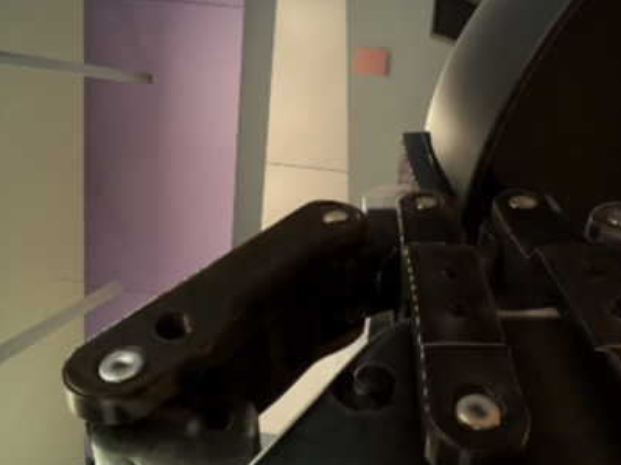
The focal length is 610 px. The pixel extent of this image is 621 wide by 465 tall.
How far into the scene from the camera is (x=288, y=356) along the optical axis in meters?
0.10

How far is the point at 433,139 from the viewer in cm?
14.7

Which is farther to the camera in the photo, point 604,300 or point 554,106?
point 554,106

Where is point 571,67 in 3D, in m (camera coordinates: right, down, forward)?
(0.084, -0.053, 0.188)

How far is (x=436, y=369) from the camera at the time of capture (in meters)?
0.07

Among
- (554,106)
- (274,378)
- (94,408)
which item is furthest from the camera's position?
(554,106)

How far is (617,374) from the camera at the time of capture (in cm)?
7.3

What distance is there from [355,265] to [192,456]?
46 millimetres

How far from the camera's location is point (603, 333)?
7.9 cm

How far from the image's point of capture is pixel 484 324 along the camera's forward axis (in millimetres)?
81

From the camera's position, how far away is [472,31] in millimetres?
143

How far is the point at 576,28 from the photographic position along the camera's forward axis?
18.2 cm

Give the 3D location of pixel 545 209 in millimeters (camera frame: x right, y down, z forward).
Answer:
(46, -5, 116)

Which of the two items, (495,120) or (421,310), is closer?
(421,310)

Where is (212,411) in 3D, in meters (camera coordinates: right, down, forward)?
(-0.014, 0.026, 0.091)

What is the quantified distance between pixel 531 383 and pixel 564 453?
0.01 meters

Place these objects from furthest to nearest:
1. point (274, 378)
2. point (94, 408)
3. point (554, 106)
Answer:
1. point (554, 106)
2. point (274, 378)
3. point (94, 408)

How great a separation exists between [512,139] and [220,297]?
0.14 m

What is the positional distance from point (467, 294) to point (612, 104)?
0.15 meters

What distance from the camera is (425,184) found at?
0.13 m

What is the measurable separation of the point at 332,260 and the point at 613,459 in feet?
0.18

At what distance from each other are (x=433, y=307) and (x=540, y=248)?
2.5cm

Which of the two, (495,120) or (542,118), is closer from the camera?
(495,120)
